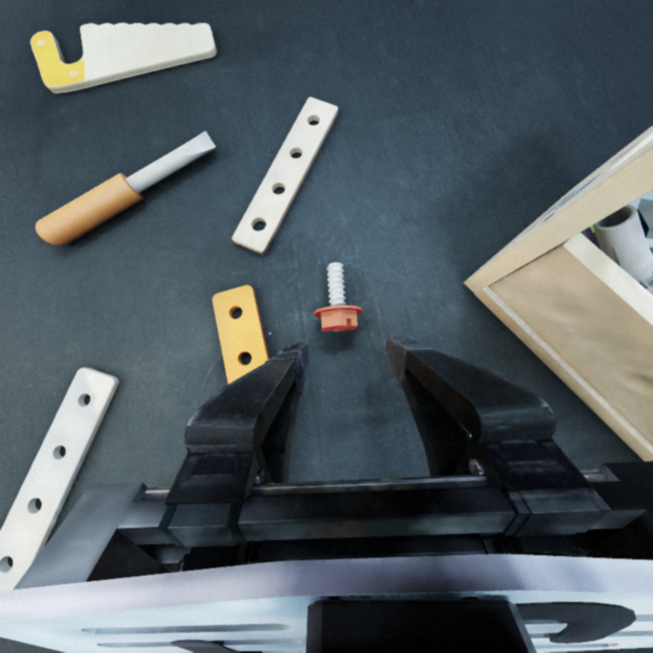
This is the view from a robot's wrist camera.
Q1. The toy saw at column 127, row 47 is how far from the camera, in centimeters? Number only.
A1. 23.9

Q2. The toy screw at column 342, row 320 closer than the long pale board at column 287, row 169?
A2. Yes

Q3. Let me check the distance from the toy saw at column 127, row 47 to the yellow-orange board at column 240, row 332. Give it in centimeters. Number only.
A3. 30.3

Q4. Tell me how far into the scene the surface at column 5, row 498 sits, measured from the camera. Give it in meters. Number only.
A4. 0.176

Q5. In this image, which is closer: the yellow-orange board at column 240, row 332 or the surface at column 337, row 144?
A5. yellow-orange board at column 240, row 332

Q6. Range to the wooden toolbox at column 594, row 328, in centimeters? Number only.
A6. 13.7

